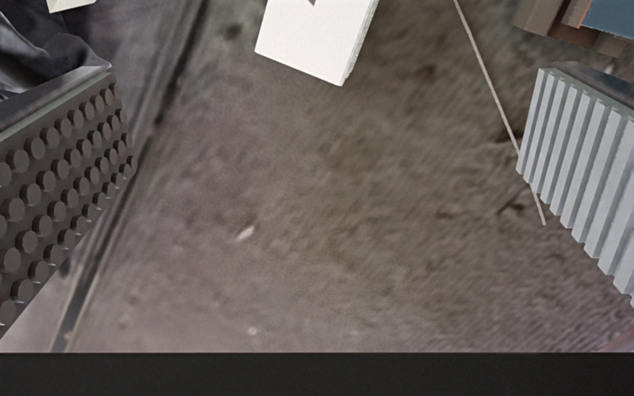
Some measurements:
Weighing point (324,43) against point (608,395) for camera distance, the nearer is point (608,395).
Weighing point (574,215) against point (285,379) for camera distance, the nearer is point (285,379).
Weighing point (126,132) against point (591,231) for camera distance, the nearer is point (591,231).
